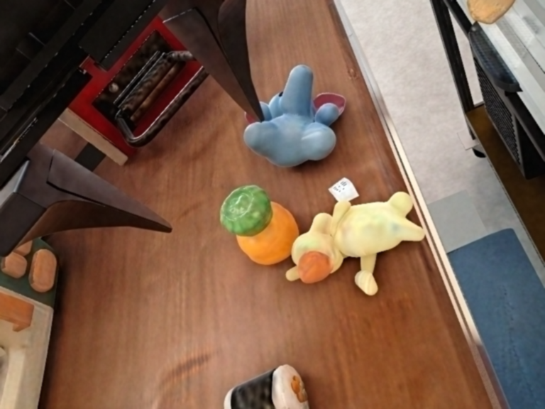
Range to the yellow plush duck toy @ (377, 220) in mm? Reply in plain English.
About 240 mm.
does the point at (161, 50) sit further than 200 mm away from the lens
Yes.
Give me the direct distance from the point at (198, 253) to the point at (80, 366). In mm, please. Reply in plain English.
It's about 116 mm.
